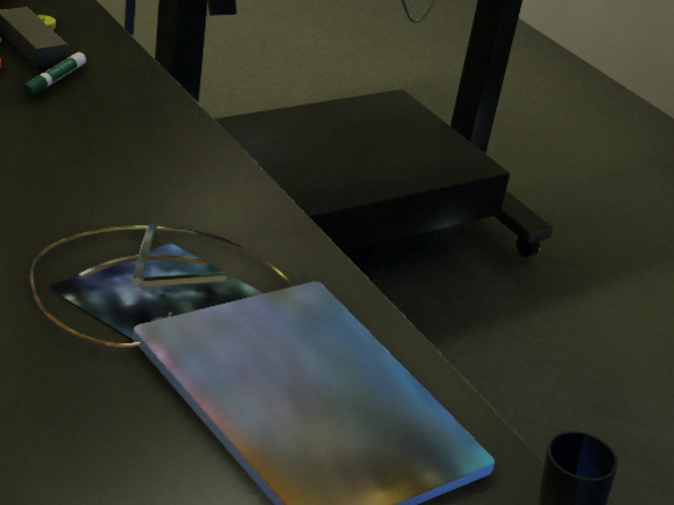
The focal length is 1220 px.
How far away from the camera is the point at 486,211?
270.5 centimetres

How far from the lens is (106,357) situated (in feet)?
3.815

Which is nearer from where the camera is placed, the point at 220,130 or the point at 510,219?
the point at 220,130

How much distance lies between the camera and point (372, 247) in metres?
2.738

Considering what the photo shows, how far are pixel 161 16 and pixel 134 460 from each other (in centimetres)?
137.2

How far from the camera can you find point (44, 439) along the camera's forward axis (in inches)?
41.73

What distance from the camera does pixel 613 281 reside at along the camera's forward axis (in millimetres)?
2761

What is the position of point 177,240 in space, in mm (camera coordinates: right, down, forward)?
(-175, -13, 1343)

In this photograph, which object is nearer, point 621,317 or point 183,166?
point 183,166

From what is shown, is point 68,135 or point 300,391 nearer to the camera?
point 300,391

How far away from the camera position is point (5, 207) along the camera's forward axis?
135.0cm

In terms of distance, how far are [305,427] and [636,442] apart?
136.3cm

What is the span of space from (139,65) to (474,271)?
1.218 m

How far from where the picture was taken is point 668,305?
271.1 cm

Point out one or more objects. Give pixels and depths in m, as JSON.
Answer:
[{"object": "gray block", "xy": [8, 21], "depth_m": 1.676}, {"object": "laptop", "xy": [327, 457], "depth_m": 1.067}, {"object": "dark cylinder", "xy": [580, 472], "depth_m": 0.894}]

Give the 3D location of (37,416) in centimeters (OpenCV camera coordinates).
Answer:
(-26.4, 14.5, 108.2)

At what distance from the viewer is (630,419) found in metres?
2.358

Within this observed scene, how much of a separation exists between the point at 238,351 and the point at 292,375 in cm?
5.9
